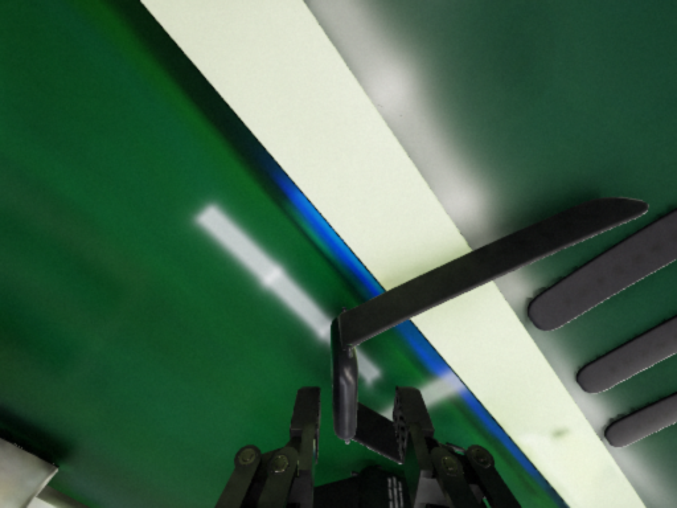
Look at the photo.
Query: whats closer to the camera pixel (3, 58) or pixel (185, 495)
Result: pixel (3, 58)
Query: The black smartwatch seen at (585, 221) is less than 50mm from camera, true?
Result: no
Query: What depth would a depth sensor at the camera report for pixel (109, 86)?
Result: about 99mm
